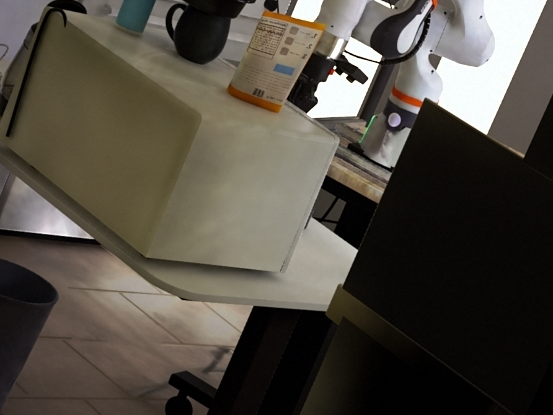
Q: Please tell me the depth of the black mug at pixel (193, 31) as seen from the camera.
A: approx. 14.3 feet
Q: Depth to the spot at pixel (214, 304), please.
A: approx. 21.4 feet
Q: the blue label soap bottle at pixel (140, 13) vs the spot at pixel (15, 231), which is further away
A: the spot at pixel (15, 231)
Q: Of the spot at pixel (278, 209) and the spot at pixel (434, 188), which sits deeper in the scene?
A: the spot at pixel (278, 209)
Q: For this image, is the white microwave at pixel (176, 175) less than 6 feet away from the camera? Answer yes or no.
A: no
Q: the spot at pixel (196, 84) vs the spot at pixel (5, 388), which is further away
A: the spot at pixel (5, 388)
